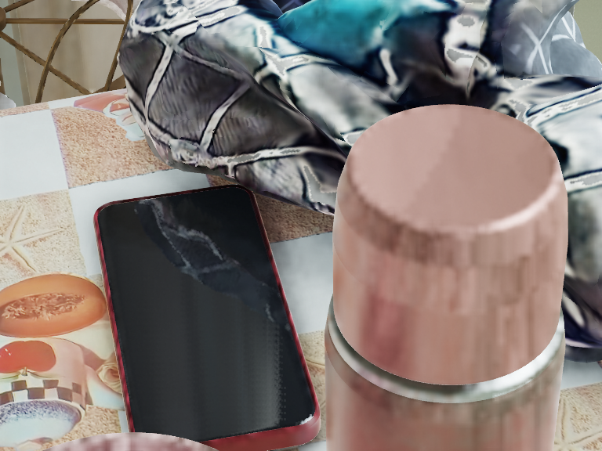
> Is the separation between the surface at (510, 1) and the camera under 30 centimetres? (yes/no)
no
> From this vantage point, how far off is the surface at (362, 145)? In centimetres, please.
Maybe 38.7 centimetres.
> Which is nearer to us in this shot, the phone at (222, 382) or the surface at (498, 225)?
Should be the surface at (498, 225).
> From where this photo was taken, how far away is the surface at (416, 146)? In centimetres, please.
Its depth is about 38.5 centimetres.
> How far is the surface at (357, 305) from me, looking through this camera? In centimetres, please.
I'd say 38.7 centimetres.
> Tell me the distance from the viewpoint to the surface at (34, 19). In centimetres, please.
It's roughly 105.6 centimetres from the lens.
